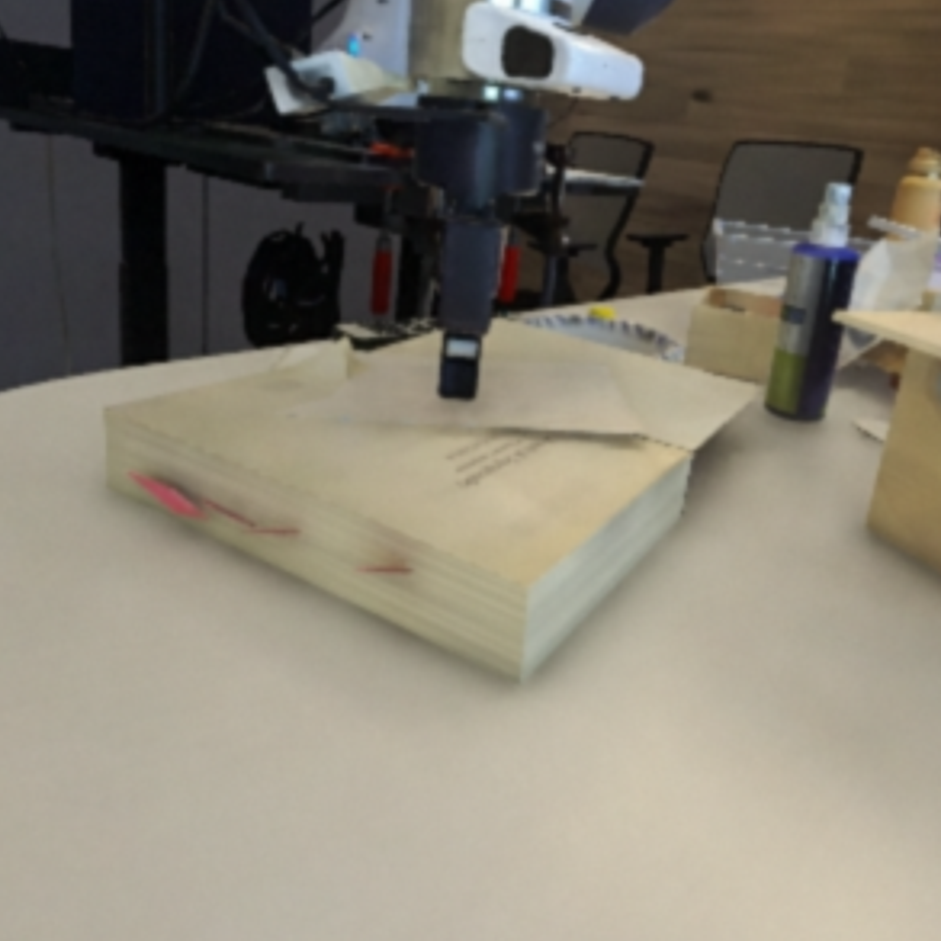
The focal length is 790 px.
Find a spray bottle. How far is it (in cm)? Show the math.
Pixel: (804, 377)
Edge pixels: (792, 420), (826, 247)
Apparent size = √((826 - 792)² + (420 - 247)²) = 176 px
Actual size ≈ 13.8 cm
Depth = focal length × actual size / apparent size = 790 × 13.8 / 176 = 61.9 cm
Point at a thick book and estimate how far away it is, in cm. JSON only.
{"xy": [502, 505], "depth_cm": 33.7}
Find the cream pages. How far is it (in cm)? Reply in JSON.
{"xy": [544, 409], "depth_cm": 45.9}
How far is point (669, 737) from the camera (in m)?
0.279
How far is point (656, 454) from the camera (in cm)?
42.0
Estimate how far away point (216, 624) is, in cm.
30.9
